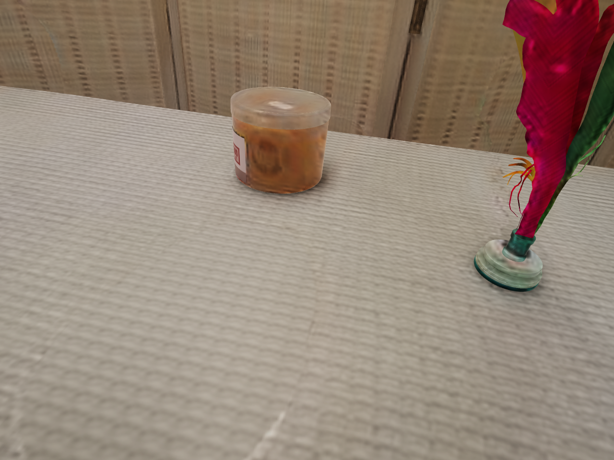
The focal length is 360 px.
Tell me how far into the scene the clear plastic tub at column 279, row 164 sits, measured from the camera. Answer: 11.3 inches or so.
Give me the direct distance from the clear plastic tub at column 279, row 164 to the spot at column 250, row 181. Answer: About 1.3 inches.
Depth to the spot at column 608, row 372, please. Answer: Around 7.1 inches.
Depth to the red decoration at column 564, row 62, please. Answer: I'd estimate 6.5 inches.
What's the depth of the spot at column 250, row 181 in this frame? Answer: Looks like 11.9 inches.
Work out how far the spot at column 277, row 348 is from the camera's viewpoint. Answer: I'd say 7.0 inches.
